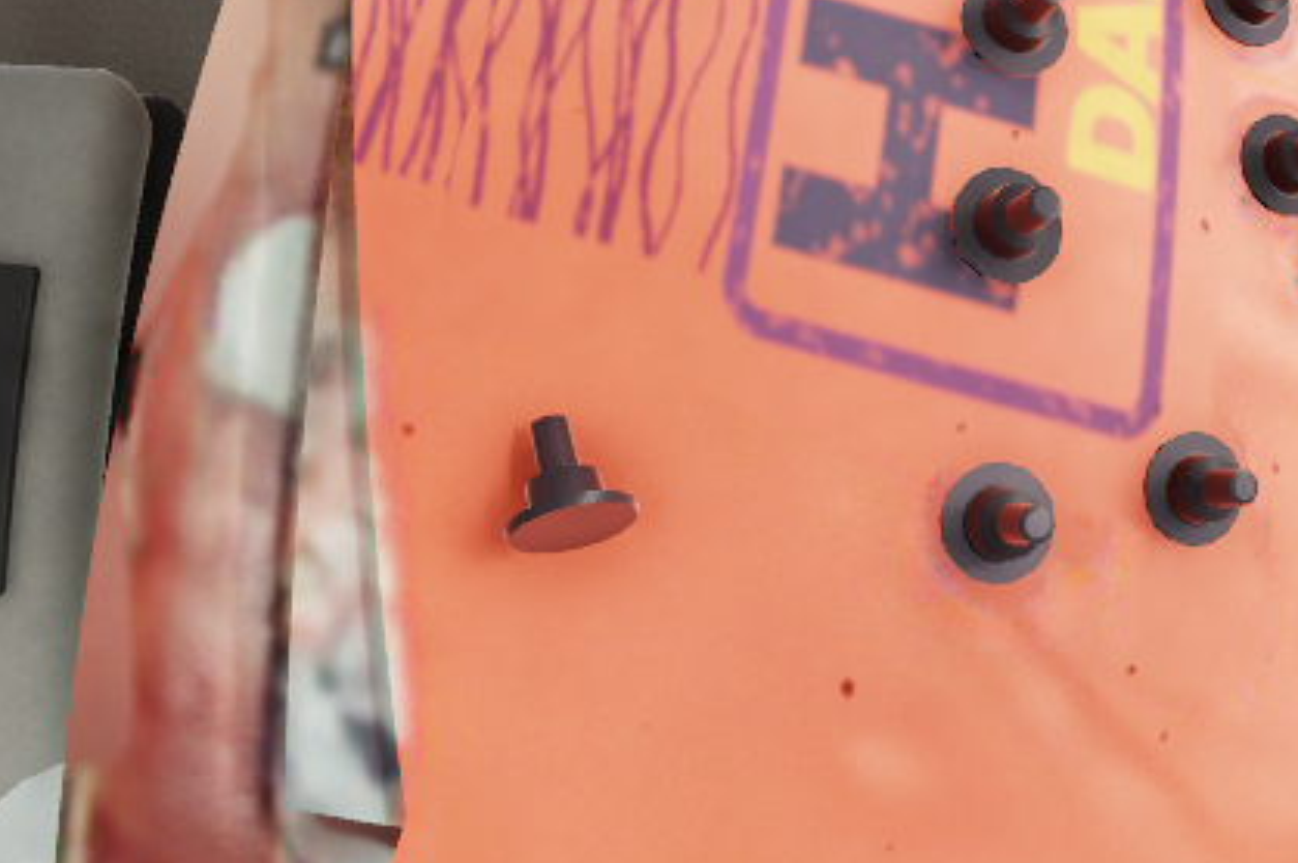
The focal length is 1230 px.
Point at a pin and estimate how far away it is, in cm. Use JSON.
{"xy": [992, 532], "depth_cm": 13.4}
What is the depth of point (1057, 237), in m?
0.144
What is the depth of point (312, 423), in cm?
13.4
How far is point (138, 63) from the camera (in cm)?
86.2
